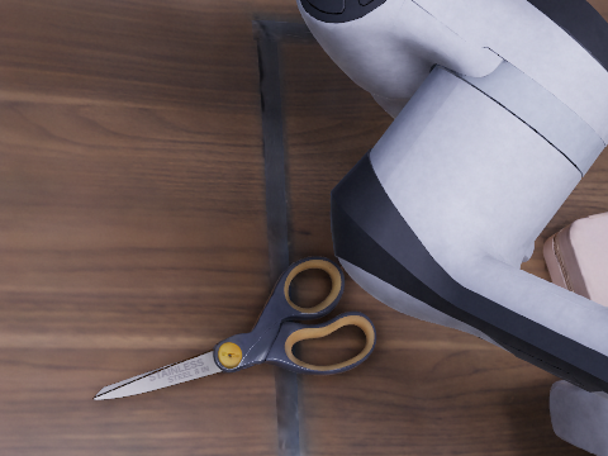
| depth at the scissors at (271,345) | 99.5 centimetres |
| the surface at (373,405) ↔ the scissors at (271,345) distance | 8.8 centimetres |
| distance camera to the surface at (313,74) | 108.9 centimetres |
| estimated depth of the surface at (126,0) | 106.0 centimetres |
